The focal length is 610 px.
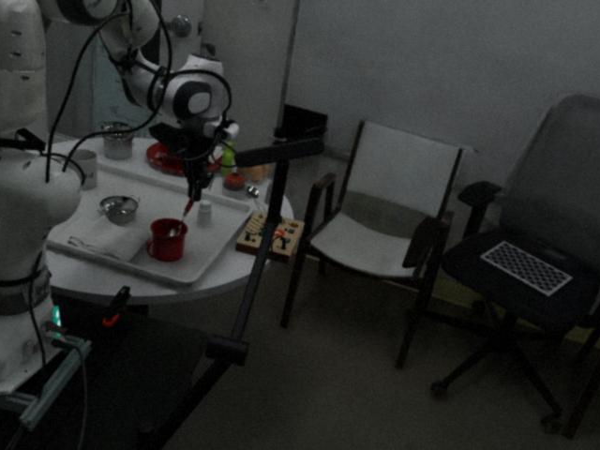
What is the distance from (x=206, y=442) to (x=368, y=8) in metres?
1.727

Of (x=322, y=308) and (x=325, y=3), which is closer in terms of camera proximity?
(x=325, y=3)

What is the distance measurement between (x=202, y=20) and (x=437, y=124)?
1.112 m

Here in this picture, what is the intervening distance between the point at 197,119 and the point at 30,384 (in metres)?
0.643

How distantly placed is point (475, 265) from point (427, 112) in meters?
0.696

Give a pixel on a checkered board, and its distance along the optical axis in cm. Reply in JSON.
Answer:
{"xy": [520, 265], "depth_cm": 226.4}

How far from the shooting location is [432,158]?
254.2 centimetres

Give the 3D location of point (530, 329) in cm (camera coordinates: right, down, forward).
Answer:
(106.4, 48.3, 280.8)

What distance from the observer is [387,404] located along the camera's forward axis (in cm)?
225.9

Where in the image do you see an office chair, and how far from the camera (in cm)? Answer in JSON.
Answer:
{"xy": [561, 201], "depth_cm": 234.7}

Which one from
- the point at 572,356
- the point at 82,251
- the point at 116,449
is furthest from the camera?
the point at 572,356

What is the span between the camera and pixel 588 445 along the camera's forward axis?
7.334 feet

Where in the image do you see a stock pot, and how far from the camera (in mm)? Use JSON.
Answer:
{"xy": [117, 151], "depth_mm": 1972}

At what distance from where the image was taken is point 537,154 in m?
2.360

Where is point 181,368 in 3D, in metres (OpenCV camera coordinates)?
(-0.237, 0.288, 1.228)

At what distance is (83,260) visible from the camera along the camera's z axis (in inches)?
59.18

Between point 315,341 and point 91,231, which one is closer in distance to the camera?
point 91,231

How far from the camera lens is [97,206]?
171.4cm

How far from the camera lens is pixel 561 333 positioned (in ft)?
6.746

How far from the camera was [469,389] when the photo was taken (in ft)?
7.863

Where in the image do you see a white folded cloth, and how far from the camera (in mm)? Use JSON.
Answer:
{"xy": [83, 229], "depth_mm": 1537}
